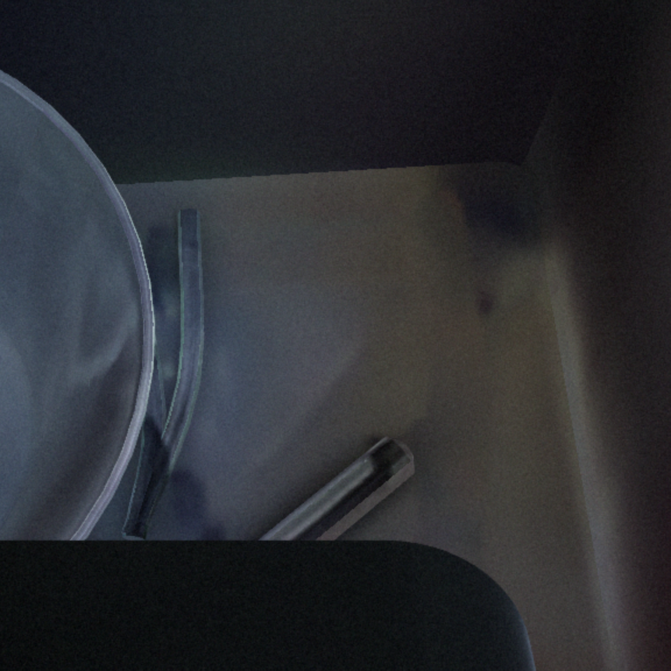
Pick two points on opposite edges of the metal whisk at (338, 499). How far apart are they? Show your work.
Physical size ≈ 2.0 cm
Edges: (326, 484), (356, 521)
Size in pixels = √((356 - 326)² + (521 - 484)²) = 48 px
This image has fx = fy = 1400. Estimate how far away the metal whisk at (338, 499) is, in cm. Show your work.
Depth = focal length × physical size / size in pixels = 1400 × 2.0 / 48 = 58.3 cm
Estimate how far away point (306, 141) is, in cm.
63.0
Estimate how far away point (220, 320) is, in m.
0.624
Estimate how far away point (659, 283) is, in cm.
50.9
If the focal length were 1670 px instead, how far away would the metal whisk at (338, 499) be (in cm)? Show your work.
Depth = focal length × physical size / size in pixels = 1670 × 2.0 / 48 = 69.6 cm
